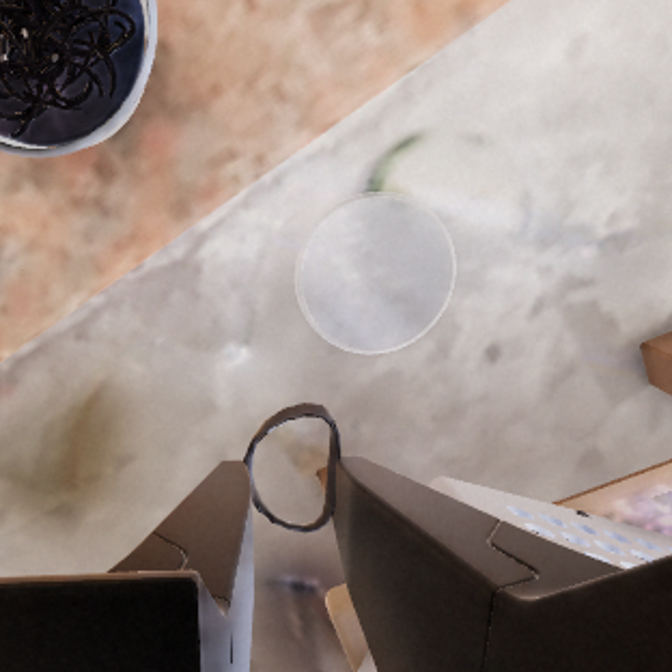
* **the spot at pixel (470, 526) z distance from camera:** 3.2 inches
* **more remote of the small rubber ring at (304, 408) and the rubber bands at (54, 48):** the rubber bands
* **the clear lid at (386, 296) depth (from camera):** 15.2 inches
* **direct distance the clear lid at (386, 296)–the small rubber ring at (304, 408):** 11.1 inches
* **the spot at pixel (455, 584) distance from lens:** 2.8 inches
